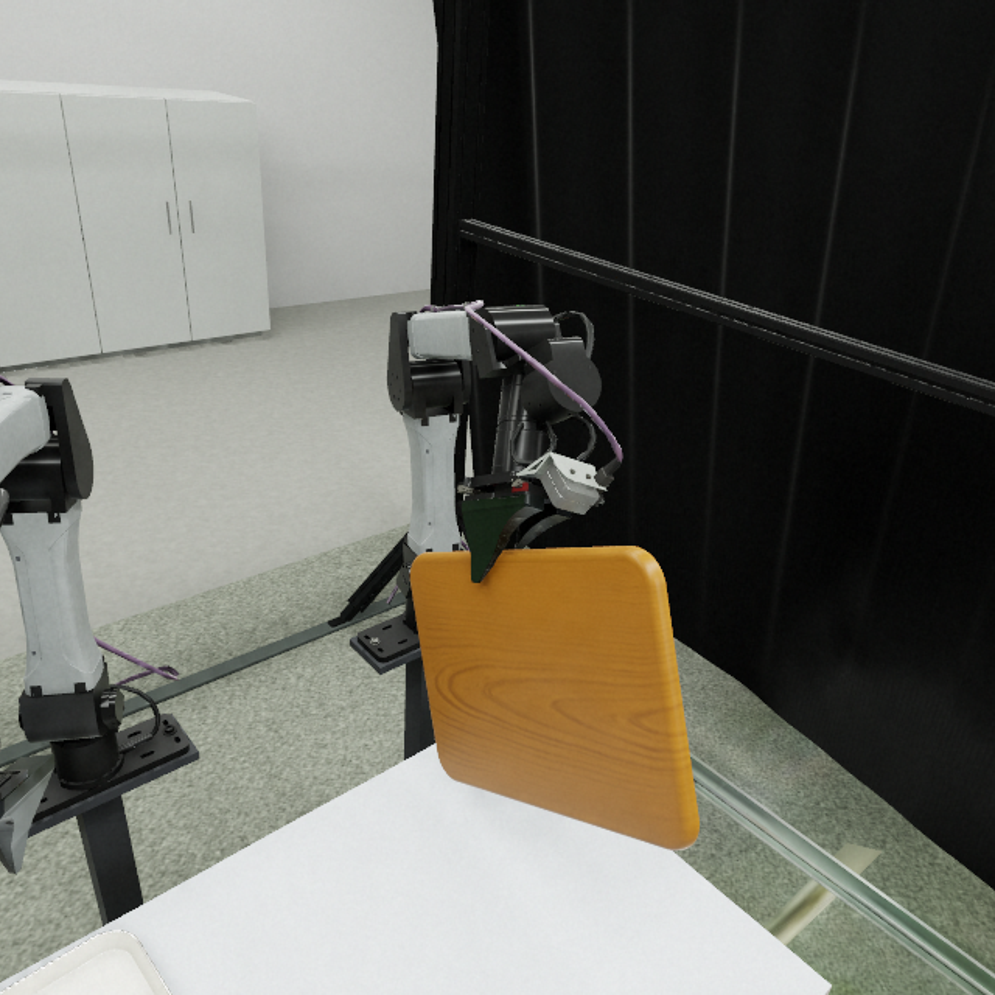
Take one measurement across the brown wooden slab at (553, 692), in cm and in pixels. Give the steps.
Real size ≈ 26.2 cm
Edges: (533, 548), (571, 818)
Size in pixels = sqrt((571 - 533)^2 + (818 - 548)^2) = 273 px
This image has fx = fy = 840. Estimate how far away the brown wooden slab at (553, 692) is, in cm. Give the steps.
Distance from the camera = focal length * real size / size in pixels = 840 * 26.2 / 273 = 80.6 cm
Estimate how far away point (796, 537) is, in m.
1.845
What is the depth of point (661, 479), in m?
2.121
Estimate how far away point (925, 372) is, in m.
1.299
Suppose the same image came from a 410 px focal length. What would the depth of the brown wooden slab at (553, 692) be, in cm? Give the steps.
Distance from the camera = focal length * real size / size in pixels = 410 * 26.2 / 273 = 39.3 cm
